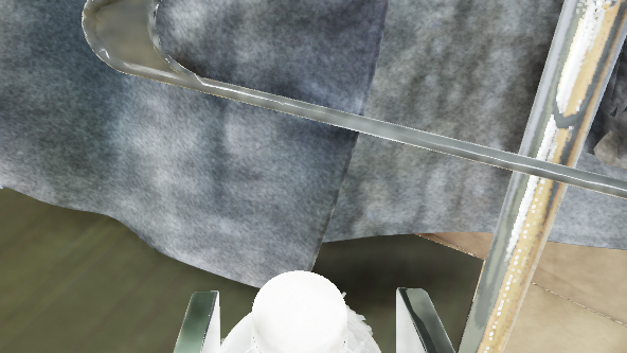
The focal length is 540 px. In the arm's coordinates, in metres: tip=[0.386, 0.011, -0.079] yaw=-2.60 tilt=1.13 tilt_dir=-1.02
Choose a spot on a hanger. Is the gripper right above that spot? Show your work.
Hanger: pixel (110, 10)
Where the gripper would land: (309, 325)
Offset right in the picture ≈ -0.087 m
Offset up in the picture ≈ 0.138 m
Picture right, in the arm's axes = (cos(yaw), sin(yaw)) = (cos(-2.60), sin(-2.60)) = (-0.857, -0.516)
Picture up, in the arm's axes = (-sin(yaw), cos(yaw)) = (0.516, -0.857)
Move = offset right × picture right + offset up × picture up = -0.087 × (-0.857, -0.516) + 0.138 × (0.516, -0.857) = (0.146, -0.073) m
New position = tip + move = (0.386, 0.011) + (0.146, -0.073) = (0.532, -0.062) m
Distance to move = √(0.146² + (-0.073)²) = 0.163 m
Lined up (within 0.02 m)? 0.163 ≥ 0.02, so no
